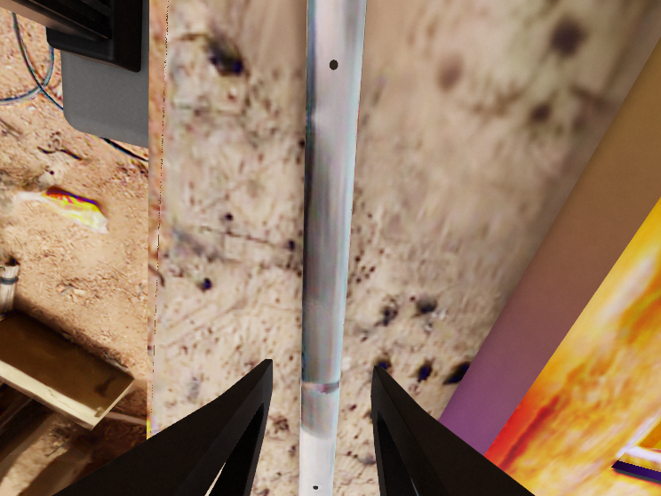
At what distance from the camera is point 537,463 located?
0.110 metres

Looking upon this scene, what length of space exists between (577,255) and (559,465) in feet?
0.267

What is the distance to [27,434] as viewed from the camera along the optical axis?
1.034 m

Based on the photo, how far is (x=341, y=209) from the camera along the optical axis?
0.103 m

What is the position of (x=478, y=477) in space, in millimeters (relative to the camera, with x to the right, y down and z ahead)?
(26, 41, 51)

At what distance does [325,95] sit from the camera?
91 mm

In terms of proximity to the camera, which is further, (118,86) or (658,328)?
(118,86)

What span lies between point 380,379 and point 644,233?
8.7 cm

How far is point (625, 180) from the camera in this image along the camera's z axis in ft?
0.291

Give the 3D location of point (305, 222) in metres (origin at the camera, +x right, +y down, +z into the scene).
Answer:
(-0.010, -0.010, 0.107)

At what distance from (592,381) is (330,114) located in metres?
0.125

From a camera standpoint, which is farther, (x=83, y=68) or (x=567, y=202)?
(x=83, y=68)

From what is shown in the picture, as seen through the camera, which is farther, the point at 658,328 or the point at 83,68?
the point at 83,68

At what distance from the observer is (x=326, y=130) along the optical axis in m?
0.094

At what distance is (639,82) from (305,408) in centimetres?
17.5

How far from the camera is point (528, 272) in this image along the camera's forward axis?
4.52 inches

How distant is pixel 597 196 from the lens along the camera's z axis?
96mm
